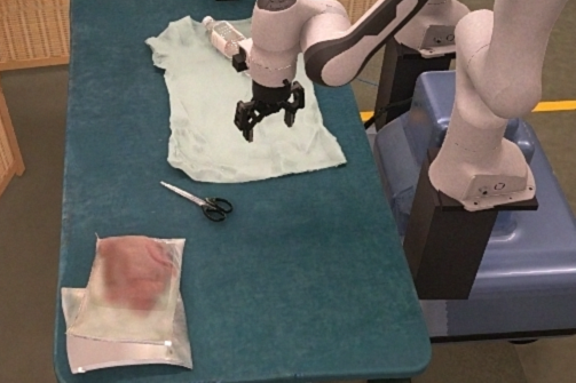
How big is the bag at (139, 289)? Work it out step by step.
True size ≈ 17.3 cm
Edge pixels: (88, 283), (178, 294)
Size in pixels = √((178 − 88)² + (294 − 283)²) = 91 px
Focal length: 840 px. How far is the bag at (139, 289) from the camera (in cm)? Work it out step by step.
Depth = focal length × true size ÷ size in pixels = 840 × 17.3 ÷ 91 = 159.7 cm
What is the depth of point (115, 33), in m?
2.24
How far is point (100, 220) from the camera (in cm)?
178.7
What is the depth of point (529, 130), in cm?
247.7
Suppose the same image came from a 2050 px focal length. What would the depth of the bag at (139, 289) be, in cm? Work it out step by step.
Depth = focal length × true size ÷ size in pixels = 2050 × 17.3 ÷ 91 = 389.7 cm
